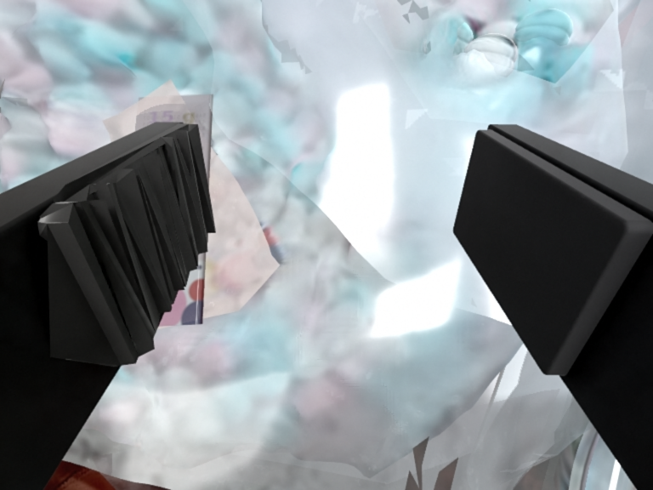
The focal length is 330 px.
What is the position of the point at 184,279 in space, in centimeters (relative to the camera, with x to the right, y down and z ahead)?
(-3.0, 0.7, 6.9)

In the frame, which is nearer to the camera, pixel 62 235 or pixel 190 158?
pixel 62 235

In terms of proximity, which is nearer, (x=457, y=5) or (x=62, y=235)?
(x=62, y=235)

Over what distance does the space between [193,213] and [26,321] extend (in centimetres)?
4.2

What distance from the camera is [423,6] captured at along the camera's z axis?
0.172 metres

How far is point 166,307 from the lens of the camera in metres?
0.061

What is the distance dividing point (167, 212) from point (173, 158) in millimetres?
10

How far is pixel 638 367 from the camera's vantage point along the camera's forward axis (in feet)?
0.128

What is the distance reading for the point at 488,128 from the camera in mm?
76

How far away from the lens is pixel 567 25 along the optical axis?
167 mm

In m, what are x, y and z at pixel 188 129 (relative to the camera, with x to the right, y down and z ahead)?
(-0.030, -0.025, 0.073)

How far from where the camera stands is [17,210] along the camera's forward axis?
37 mm

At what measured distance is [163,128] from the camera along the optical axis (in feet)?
0.229

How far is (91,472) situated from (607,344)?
11.90 inches

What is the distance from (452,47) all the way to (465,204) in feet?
0.450

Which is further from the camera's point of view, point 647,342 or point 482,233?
point 482,233

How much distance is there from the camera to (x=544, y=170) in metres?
0.052
